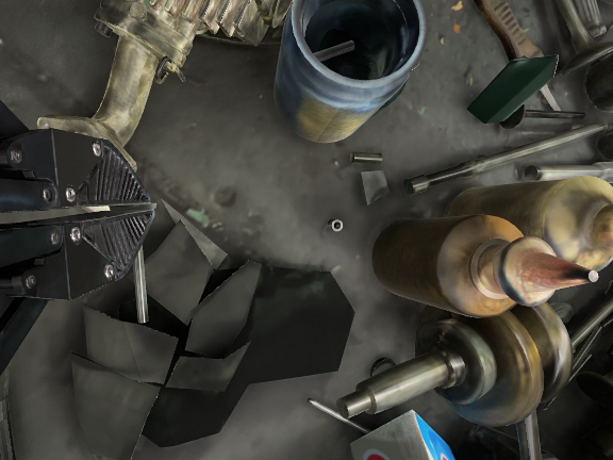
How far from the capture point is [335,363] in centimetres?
28.7

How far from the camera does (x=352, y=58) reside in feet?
0.884

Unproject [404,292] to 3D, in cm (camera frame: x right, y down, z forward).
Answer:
(6.3, 4.0, 27.1)

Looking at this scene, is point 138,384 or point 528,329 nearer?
point 138,384

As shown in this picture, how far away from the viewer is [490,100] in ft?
1.004

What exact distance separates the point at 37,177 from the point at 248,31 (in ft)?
0.591

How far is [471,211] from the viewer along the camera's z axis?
11.59 inches

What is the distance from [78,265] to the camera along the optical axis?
0.406ft

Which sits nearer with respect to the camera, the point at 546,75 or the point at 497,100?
the point at 546,75

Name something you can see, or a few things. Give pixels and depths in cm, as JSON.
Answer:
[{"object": "black angular sheet", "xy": [271, 308], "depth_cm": 27.6}, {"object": "small engine valve", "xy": [142, 308], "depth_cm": 19.6}, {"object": "crankshaft", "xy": [508, 382], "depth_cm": 25.6}, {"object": "brown bottle", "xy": [409, 250], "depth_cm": 25.0}]

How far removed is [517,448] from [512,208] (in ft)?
0.554

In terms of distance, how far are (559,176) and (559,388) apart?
160 millimetres

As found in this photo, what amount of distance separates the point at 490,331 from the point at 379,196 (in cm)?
11.2

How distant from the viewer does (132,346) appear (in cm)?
23.7

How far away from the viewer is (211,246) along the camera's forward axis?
10.90 inches

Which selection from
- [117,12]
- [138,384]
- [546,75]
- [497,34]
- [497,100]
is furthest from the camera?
[497,34]

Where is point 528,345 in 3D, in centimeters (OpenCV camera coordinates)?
(12.7, 6.7, 24.9)

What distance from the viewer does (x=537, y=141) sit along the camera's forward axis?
33.9cm
